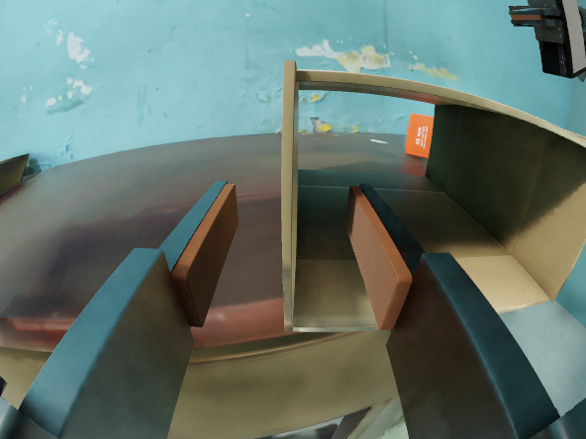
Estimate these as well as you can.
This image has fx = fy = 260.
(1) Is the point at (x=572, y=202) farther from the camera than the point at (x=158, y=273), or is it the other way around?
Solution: The point at (x=572, y=202)
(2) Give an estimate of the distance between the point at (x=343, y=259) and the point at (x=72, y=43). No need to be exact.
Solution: 0.57 m
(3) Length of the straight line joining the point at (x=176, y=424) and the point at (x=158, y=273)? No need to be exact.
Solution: 0.22 m
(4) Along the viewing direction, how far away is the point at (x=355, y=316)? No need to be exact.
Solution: 0.09 m
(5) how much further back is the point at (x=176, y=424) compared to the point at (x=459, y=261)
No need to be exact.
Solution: 0.03 m
